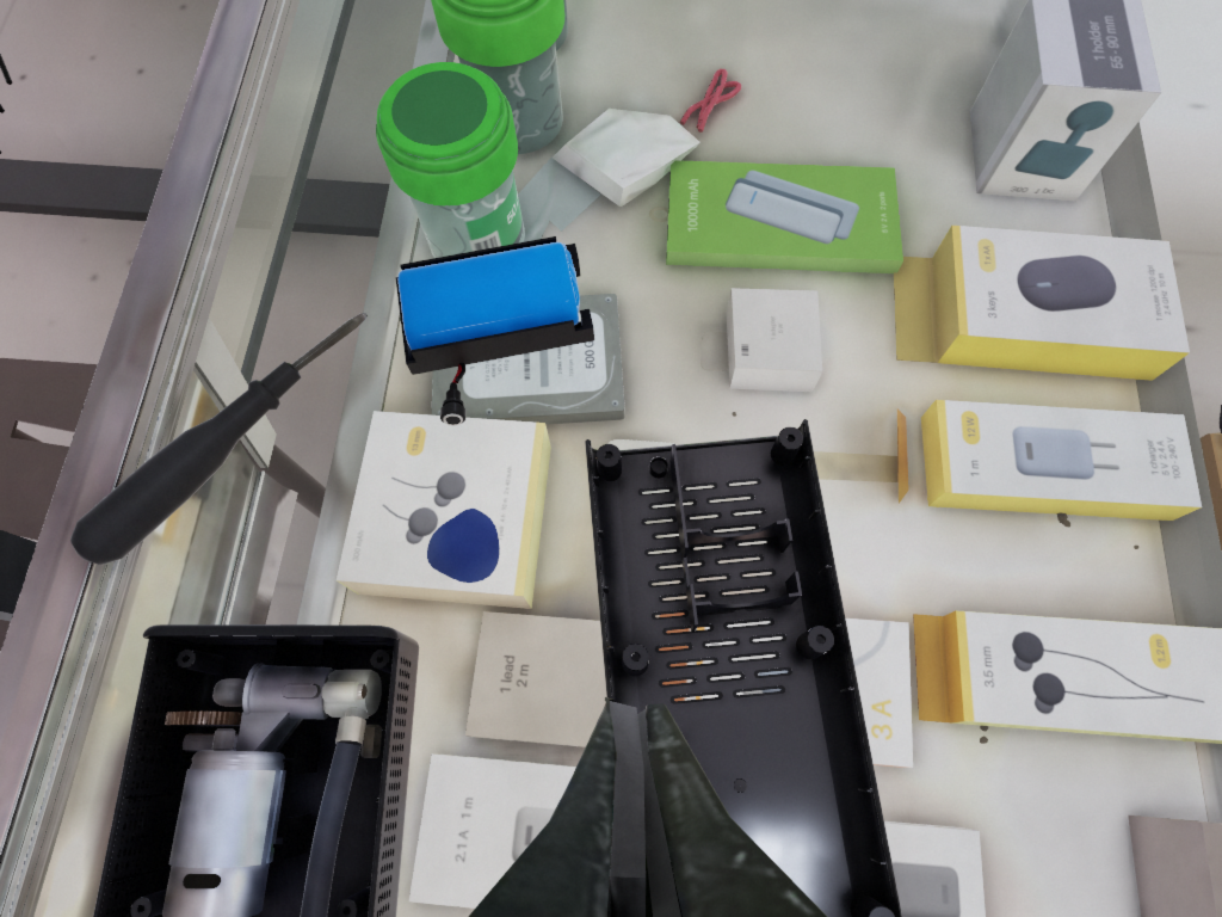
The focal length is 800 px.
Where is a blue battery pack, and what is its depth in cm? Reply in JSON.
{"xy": [444, 319], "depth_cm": 31.2}
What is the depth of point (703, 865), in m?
0.07
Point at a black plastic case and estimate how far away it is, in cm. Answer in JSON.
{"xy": [829, 793], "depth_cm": 27.0}
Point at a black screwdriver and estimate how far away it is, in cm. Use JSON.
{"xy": [100, 529], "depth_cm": 28.8}
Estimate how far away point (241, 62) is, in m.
0.39
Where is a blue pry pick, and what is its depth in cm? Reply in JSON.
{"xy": [468, 554], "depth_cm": 30.1}
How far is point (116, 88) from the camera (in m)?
1.35
